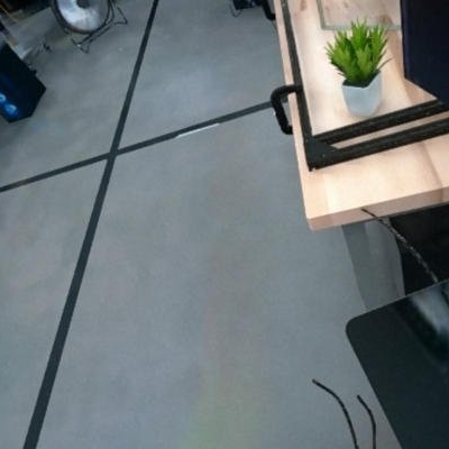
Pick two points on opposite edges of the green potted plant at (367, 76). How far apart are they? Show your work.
Actual size ≈ 16.1 cm
Edges: (351, 23), (376, 107)
Size in the image = √((376 - 351)² + (107 - 23)²) = 88 px
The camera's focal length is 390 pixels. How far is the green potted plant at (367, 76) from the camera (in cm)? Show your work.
Distance = focal length · actual size / size in the image = 390 · 16.1 / 88 = 71.4 cm
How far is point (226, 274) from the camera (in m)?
1.67
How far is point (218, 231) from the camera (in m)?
1.84
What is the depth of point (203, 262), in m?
1.76
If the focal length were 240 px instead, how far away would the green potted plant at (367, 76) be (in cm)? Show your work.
Distance = focal length · actual size / size in the image = 240 · 16.1 / 88 = 43.9 cm
